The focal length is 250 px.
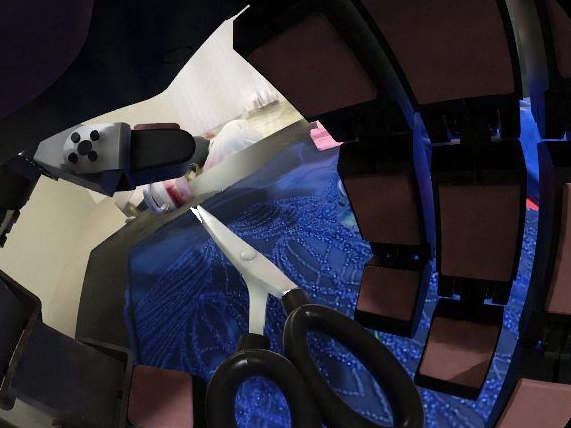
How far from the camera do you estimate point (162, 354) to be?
0.683 ft

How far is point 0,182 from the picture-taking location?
0.114 m

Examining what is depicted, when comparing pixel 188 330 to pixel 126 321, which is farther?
pixel 126 321

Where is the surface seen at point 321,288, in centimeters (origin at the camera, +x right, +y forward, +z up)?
(3.5, 22.6, -7.1)

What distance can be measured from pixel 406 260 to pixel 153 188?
0.482 meters

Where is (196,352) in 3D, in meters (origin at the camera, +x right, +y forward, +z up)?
(-0.086, 0.203, -0.135)

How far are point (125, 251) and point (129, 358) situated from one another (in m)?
0.451

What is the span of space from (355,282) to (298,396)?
6.64 inches

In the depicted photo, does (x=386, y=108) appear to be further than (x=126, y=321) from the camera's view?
No

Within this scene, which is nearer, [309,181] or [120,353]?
[120,353]

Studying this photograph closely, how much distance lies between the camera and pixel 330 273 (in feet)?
0.778

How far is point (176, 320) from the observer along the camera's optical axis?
243 mm

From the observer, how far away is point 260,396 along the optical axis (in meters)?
0.155

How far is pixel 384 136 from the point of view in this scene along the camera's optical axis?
0.073m

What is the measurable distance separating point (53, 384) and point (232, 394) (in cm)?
6.0

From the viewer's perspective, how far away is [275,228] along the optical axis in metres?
0.324

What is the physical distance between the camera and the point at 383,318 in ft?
0.280
